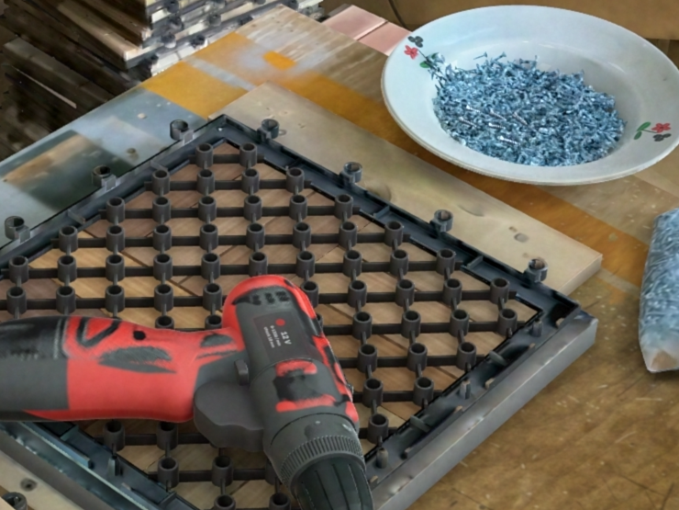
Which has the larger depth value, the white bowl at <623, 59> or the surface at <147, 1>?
I'd go with the surface at <147, 1>.
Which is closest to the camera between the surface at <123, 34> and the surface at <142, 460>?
Closer: the surface at <142, 460>
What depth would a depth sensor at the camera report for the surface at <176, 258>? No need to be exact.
4 feet from the camera.
